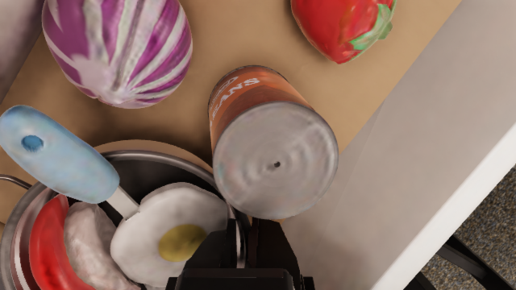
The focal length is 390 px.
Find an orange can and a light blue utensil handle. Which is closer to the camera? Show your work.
Orange can: at (272, 162), depth: about 13.1 cm
Light blue utensil handle: at (18, 133), depth: about 10.1 cm
Compare the depths: 10.1 < 13.1
Answer: light blue utensil handle
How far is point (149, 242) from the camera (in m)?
0.163
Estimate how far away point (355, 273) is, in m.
0.159
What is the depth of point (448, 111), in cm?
16.1
